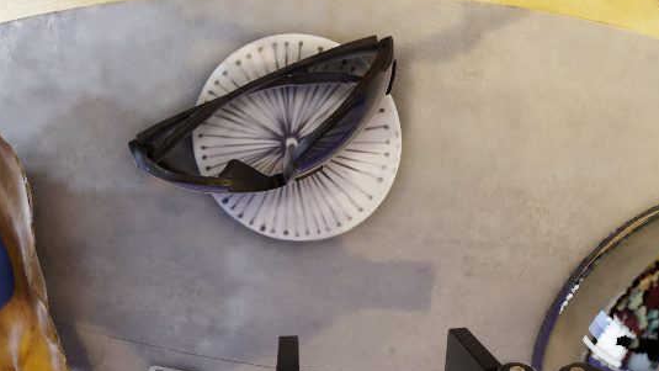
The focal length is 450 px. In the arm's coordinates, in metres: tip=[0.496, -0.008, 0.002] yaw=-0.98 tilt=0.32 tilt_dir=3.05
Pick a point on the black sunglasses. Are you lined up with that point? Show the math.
Black sunglasses: at (346, 128)
Where the gripper would land: (379, 259)
Gap right in the picture ≈ -0.016 m
Gap up in the picture ≈ 0.076 m
Picture right, in the arm's axes = (cos(yaw), sin(yaw)) = (cos(-0.98), sin(-0.98)) = (0.557, -0.830)
Picture up, in the arm's axes = (-sin(yaw), cos(yaw)) = (0.830, 0.557)
Move = gap right · picture right + gap up · picture up = -0.016 · (0.557, -0.830) + 0.076 · (0.830, 0.557) = (0.054, 0.056) m
Target = tip + move = (0.496, -0.008) + (0.054, 0.056) = (0.550, 0.048) m
Distance to move = √(0.054² + 0.056²) = 0.078 m
Lined up (within 0.02 m)? 0.078 ≥ 0.02, so no
